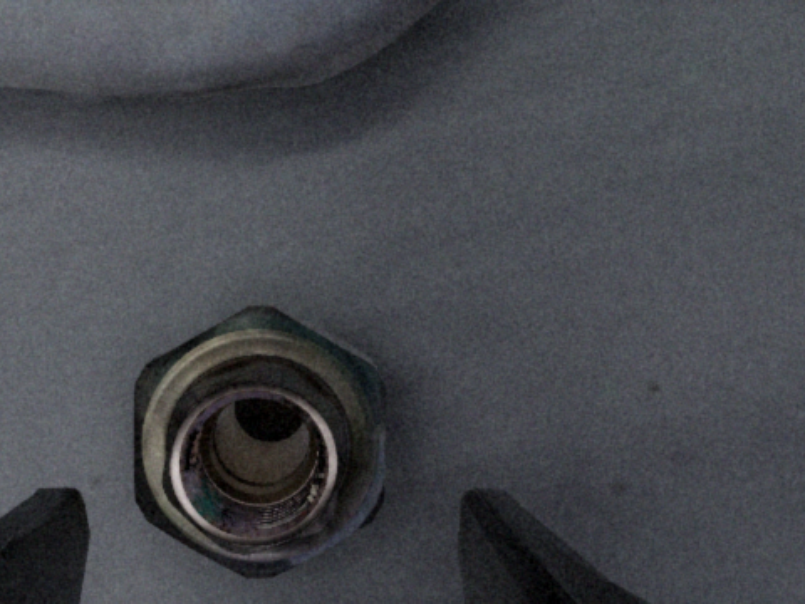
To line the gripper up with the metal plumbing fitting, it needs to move 1.2 cm to the left.
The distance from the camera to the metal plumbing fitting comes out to 16.3 cm.
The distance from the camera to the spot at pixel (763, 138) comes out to 20.1 cm.
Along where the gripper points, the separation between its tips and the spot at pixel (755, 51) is 9.0 cm.
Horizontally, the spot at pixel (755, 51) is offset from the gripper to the right.
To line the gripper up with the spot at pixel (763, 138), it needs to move 9.2 cm to the right.
